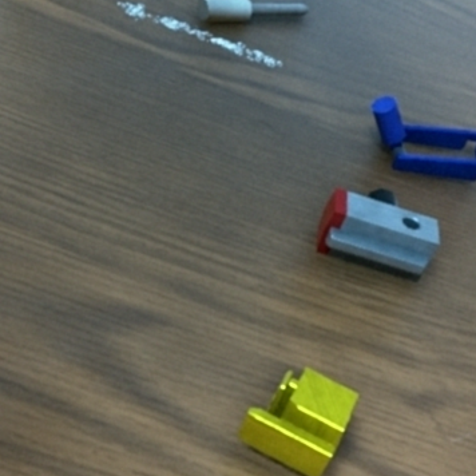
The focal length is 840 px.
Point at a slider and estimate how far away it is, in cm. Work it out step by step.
Pixel: (313, 419)
Opposite edges: (277, 459), (320, 375)
Apparent size = sqrt((320 - 277)**2 + (459 - 375)**2) = 94 px
Actual size ~ 3.1 cm
Distance = focal length * actual size / apparent size = 840 * 3.1 / 94 = 27.7 cm
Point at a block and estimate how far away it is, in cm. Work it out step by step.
Pixel: (384, 242)
Opposite edges: (323, 212), (436, 247)
Apparent size = sqrt((436 - 323)**2 + (247 - 212)**2) = 118 px
Actual size ~ 5.1 cm
Distance = focal length * actual size / apparent size = 840 * 5.1 / 118 = 36.3 cm
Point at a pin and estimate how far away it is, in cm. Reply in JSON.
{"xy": [209, 6], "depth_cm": 49.2}
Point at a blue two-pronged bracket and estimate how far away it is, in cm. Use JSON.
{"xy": [455, 141], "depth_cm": 47.4}
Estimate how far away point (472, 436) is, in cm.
32.0
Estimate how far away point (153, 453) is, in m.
0.267
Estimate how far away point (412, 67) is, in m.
0.552
